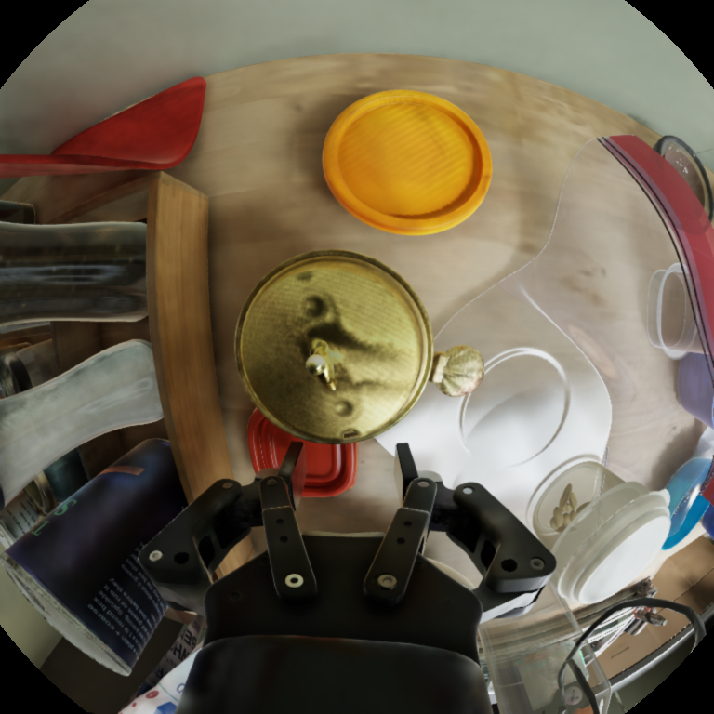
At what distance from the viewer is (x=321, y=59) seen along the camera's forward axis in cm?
13.4

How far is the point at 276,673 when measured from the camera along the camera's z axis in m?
0.030

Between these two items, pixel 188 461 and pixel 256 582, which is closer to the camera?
pixel 256 582

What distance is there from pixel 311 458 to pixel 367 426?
95 mm

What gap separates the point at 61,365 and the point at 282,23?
0.818 ft

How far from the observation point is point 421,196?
0.125 meters

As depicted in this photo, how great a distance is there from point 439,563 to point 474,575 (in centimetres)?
8.3

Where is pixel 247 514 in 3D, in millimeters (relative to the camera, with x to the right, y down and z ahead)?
(-48, 69, 116)

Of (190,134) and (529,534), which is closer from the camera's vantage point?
(529,534)

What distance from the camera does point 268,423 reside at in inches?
6.96

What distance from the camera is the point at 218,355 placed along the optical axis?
0.177m

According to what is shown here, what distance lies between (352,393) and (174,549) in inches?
3.26

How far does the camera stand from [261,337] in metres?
0.098

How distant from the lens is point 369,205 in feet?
0.416

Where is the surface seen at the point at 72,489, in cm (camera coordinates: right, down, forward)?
(-20.2, 9.4, 13.7)

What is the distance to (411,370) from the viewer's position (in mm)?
98

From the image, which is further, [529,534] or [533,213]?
[533,213]
